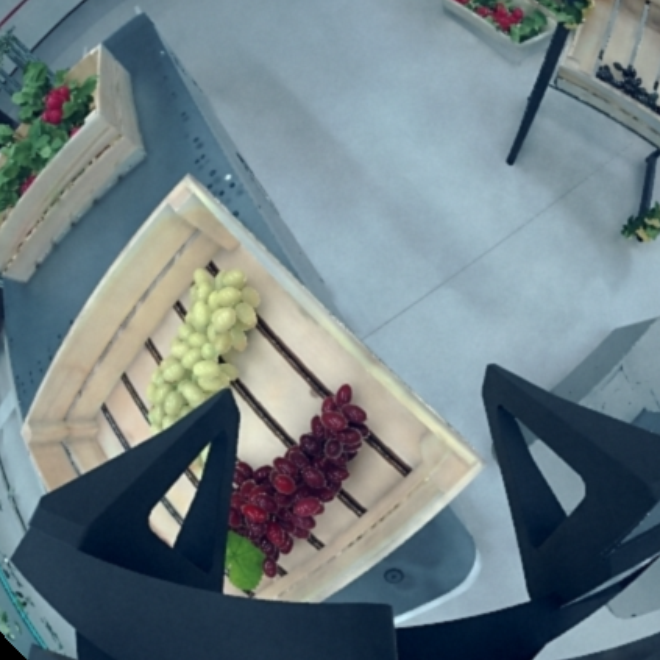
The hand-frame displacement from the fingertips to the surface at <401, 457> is 1.9 inches to the right, 9.1 inches down and 5.2 inches forward.
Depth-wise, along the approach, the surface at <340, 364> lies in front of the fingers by 8.3 inches.
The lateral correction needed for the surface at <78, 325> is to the left.
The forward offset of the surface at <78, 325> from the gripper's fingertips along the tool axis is 6.6 inches.
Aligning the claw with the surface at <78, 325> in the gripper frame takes 12.3 inches to the left and 3.1 inches down.
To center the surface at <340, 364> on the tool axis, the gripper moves 0.6 inches to the left and 6.2 inches down.
